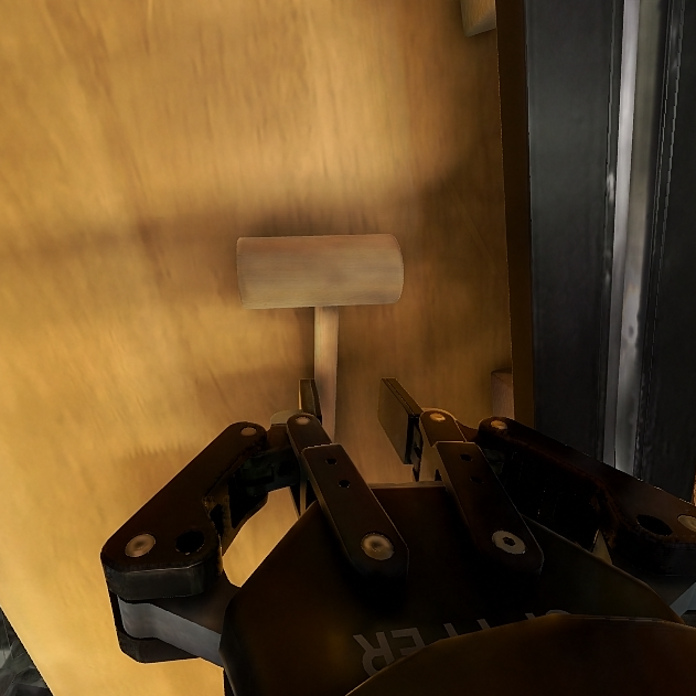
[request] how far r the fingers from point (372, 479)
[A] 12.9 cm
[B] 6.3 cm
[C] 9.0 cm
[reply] [B] 6.3 cm
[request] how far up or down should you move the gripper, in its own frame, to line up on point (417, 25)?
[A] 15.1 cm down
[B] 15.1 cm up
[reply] [B] 15.1 cm up
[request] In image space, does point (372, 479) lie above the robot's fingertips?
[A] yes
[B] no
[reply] [B] no
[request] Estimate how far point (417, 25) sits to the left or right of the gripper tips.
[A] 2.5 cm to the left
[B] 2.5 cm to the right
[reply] [B] 2.5 cm to the right
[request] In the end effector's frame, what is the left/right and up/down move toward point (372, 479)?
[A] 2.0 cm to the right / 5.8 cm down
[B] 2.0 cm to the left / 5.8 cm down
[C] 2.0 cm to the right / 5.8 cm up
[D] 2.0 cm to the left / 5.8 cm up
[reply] [A] 2.0 cm to the right / 5.8 cm down
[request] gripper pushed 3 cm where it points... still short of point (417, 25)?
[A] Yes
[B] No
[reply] [B] No
